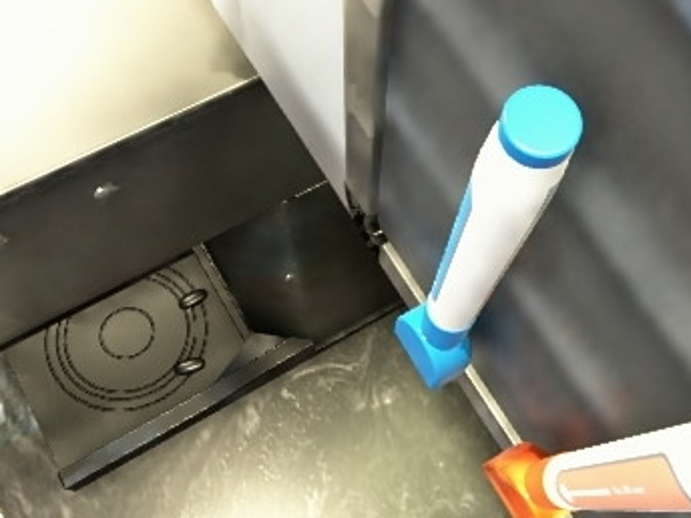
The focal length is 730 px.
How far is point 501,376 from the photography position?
0.17m

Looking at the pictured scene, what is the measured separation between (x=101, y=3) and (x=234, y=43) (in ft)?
0.18

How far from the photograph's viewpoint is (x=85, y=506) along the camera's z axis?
0.66m

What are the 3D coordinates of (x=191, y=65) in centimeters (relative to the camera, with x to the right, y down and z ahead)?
(-5.8, -7.5, 29.5)

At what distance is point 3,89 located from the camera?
29.1cm

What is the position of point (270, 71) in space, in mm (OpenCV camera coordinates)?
(-25, -65, 259)

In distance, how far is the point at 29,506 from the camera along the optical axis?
2.153ft

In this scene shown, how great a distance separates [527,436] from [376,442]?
520mm

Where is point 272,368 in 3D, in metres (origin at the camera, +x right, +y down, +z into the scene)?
(-0.063, 0.100, 0.661)

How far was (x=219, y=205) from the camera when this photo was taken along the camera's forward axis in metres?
0.36

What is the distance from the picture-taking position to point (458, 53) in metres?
0.11

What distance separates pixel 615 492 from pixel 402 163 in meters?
0.08

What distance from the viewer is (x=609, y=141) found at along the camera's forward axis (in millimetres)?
83

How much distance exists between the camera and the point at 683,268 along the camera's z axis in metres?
0.08

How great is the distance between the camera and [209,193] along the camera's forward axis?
1.147ft

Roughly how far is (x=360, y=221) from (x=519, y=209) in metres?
0.12
